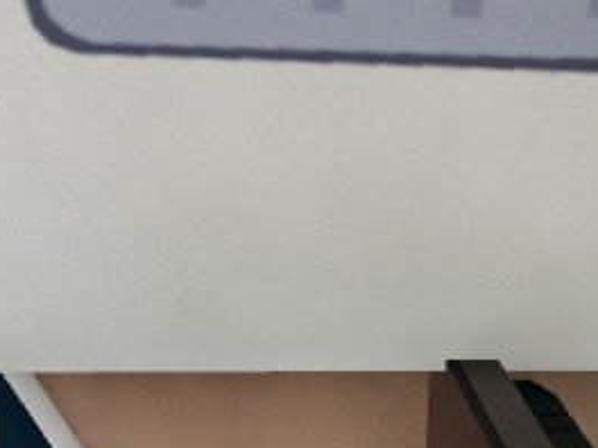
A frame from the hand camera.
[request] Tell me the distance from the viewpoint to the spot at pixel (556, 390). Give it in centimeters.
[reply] Its depth is about 18.1 centimeters.
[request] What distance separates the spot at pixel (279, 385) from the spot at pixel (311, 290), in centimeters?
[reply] I get 3.8 centimeters.
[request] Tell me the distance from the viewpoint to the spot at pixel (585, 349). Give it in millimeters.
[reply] Approximately 147 millimeters.
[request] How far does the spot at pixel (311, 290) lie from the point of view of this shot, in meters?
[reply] That's 0.144 meters.
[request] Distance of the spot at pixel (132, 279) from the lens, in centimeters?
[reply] It's 14.3 centimeters away.
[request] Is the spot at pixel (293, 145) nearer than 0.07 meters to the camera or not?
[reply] No
